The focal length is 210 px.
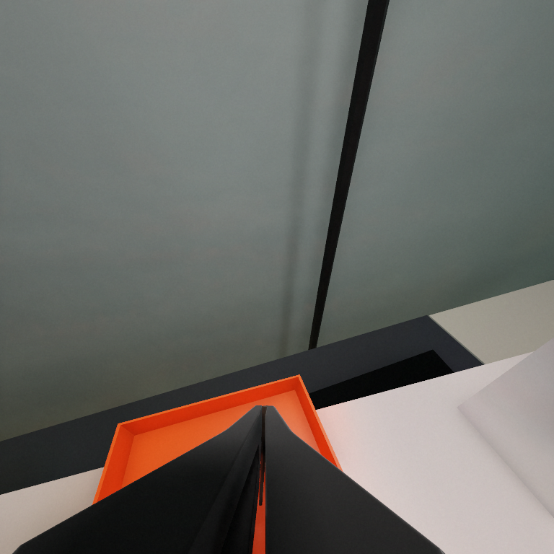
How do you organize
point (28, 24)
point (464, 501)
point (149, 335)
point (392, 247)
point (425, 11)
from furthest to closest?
point (392, 247), point (149, 335), point (425, 11), point (28, 24), point (464, 501)

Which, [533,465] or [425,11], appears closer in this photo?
[533,465]

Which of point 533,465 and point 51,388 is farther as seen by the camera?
point 51,388

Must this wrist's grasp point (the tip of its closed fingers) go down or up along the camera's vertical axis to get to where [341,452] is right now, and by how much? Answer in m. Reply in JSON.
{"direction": "down", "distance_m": 0.031}

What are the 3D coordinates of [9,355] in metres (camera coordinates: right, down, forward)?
(-0.327, 0.096, 0.256)

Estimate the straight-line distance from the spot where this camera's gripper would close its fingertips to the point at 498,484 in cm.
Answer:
12.0

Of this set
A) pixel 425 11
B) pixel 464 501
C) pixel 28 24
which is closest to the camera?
pixel 464 501

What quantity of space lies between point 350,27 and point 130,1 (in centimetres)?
16.3

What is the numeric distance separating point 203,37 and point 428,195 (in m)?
0.327

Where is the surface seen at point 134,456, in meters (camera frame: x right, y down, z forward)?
(-0.072, 0.090, 0.105)

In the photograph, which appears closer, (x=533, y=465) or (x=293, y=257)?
(x=533, y=465)

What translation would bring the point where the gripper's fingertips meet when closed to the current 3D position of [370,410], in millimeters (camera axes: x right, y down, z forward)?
(61, 19, 36)

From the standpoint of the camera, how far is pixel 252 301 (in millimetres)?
331

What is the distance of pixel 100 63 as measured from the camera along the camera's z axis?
0.144 metres

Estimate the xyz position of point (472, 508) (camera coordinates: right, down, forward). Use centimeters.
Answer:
(8.9, 10.5, 9.5)

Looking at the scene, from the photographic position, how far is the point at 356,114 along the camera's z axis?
0.172 m

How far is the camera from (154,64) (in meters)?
0.152

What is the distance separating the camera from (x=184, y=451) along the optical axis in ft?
0.352

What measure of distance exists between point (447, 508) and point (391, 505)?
2.5 cm

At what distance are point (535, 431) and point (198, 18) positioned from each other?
0.307 meters

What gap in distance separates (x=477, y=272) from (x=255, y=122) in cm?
61.9

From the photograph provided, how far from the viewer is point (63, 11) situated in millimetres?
128

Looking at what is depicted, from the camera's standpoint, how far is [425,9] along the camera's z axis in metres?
0.181

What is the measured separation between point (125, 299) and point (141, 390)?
22.4cm

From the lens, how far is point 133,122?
167mm

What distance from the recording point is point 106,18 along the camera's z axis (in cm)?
13.4

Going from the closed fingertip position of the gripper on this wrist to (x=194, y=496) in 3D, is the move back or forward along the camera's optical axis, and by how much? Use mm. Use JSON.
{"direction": "back", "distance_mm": 59}
